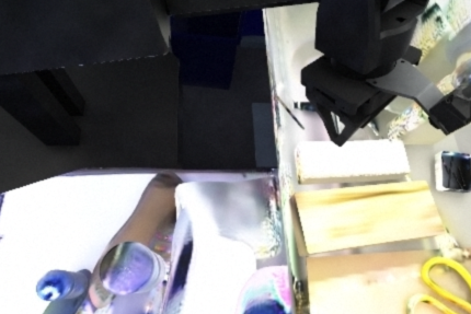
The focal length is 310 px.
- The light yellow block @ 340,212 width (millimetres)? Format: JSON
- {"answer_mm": 72}
